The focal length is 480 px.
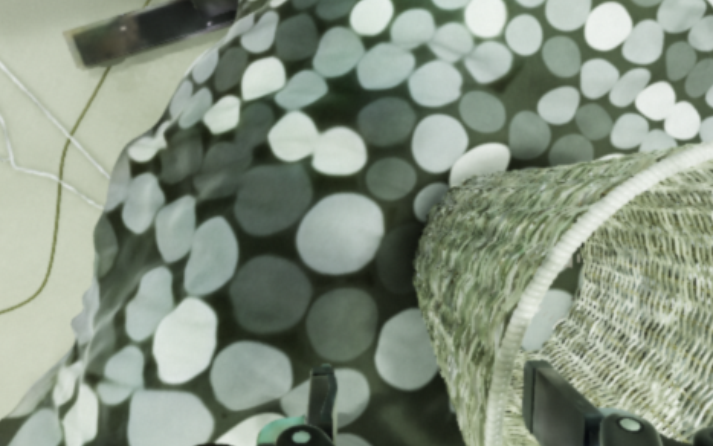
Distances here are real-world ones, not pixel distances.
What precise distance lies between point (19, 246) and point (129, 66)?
19.58 inches

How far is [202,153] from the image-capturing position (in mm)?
538

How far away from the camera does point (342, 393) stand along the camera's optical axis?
1.525 ft

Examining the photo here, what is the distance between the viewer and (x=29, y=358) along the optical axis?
116.7 cm

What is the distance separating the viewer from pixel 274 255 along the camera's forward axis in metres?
0.466

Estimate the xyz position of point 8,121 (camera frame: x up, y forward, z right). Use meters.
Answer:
(0.233, 1.096, -0.797)

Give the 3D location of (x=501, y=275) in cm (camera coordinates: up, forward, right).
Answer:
(-2.7, 24.6, 7.4)

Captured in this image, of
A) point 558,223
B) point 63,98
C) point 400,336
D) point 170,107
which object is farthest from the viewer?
point 63,98

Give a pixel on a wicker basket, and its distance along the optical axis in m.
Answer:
(493, 219), 0.305 m

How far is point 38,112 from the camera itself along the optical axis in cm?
110.3

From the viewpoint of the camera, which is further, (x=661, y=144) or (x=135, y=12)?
(x=135, y=12)

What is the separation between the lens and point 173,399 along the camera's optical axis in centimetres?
47.1

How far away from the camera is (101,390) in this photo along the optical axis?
1.753ft

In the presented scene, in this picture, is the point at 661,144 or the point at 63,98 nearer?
the point at 661,144

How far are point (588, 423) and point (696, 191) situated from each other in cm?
28.8

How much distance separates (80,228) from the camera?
3.768 ft

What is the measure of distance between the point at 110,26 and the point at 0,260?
0.621m

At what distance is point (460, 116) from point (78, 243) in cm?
104.6
